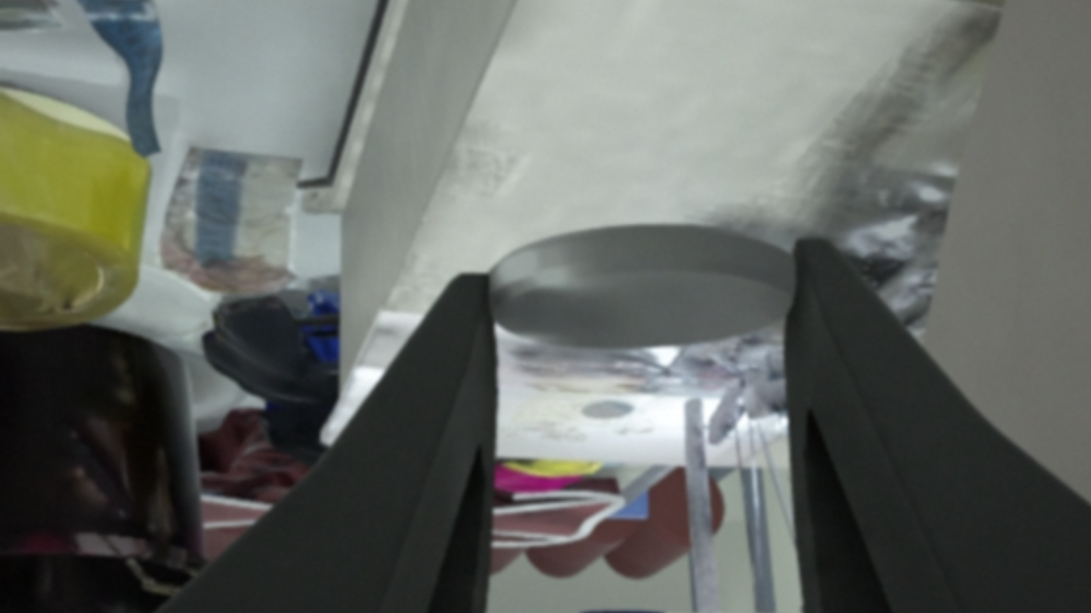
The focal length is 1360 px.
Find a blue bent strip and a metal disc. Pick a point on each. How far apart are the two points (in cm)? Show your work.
Blue bent strip: at (122, 28), depth ≈ 40.8 cm
Metal disc: at (616, 281), depth ≈ 11.1 cm
Difference across the image ≈ 15.9 cm
Depth difference = 40.8 − 11.1 = 29.7 cm
Total distance = √(difference across the image² + depth difference²) = √(15.9² + 29.7²) = 33.7 cm
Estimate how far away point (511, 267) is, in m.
0.11
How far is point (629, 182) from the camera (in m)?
0.31
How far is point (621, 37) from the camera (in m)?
0.25
